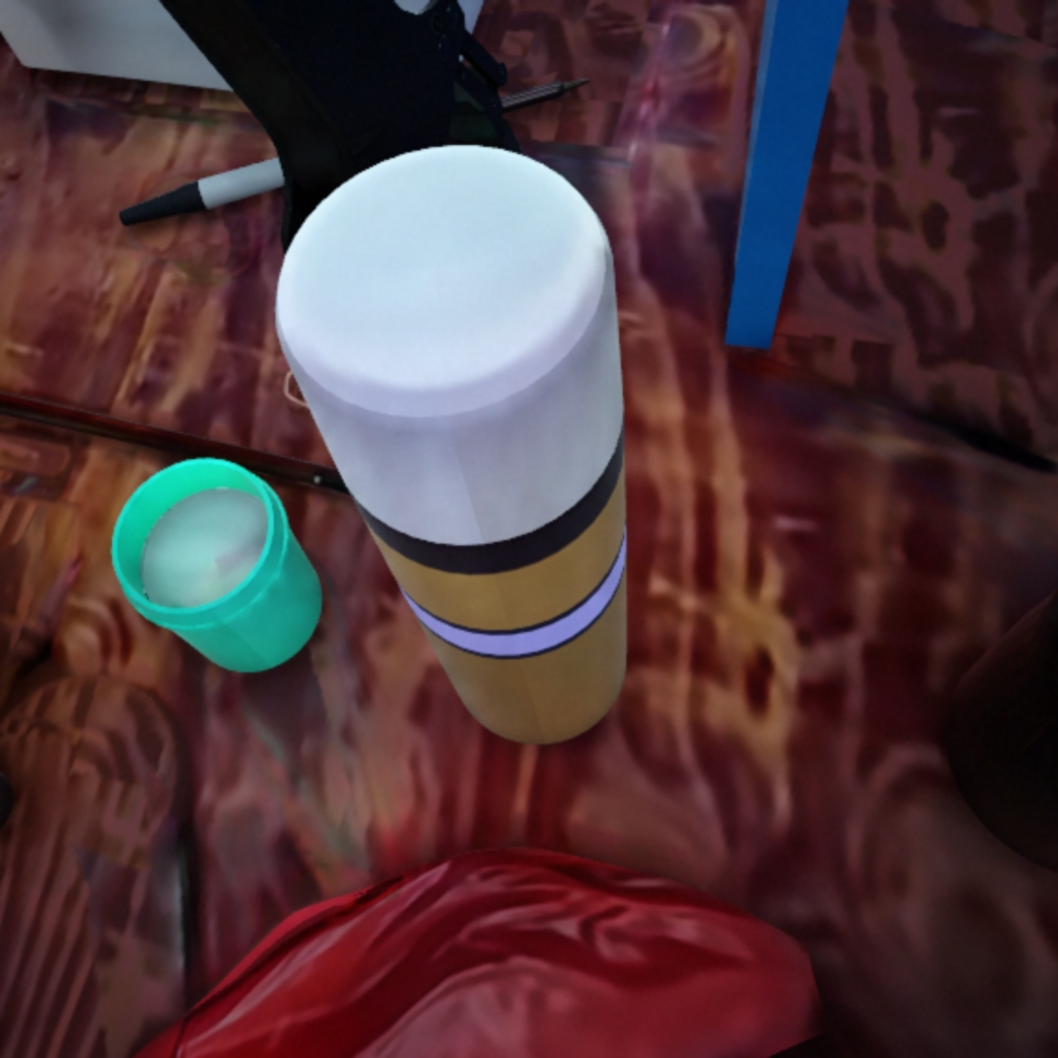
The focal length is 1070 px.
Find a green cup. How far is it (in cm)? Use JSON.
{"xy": [184, 531], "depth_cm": 39.9}
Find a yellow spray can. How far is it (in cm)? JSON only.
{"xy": [528, 641], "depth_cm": 28.3}
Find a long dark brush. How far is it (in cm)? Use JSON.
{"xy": [26, 408], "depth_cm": 49.1}
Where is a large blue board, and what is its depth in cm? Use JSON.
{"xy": [761, 239], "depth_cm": 38.2}
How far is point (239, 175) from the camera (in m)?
0.520
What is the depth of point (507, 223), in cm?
19.5
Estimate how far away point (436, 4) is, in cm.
31.0
